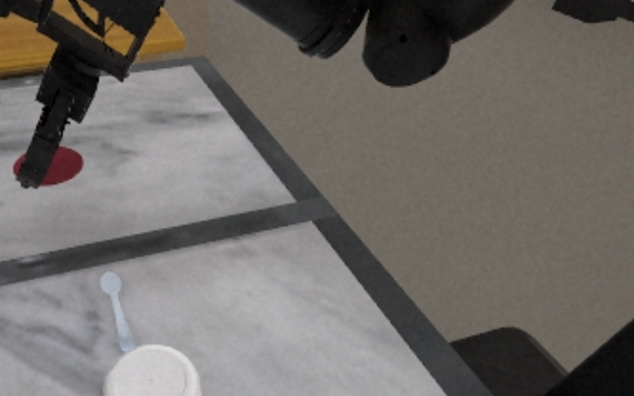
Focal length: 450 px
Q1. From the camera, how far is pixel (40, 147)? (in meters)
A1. 0.439m

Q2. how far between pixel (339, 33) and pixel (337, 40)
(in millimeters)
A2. 10mm

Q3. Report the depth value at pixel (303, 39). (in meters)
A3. 0.496m

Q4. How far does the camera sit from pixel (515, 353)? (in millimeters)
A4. 909mm

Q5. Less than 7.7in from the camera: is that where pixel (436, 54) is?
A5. no

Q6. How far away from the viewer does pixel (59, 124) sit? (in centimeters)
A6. 44.6cm

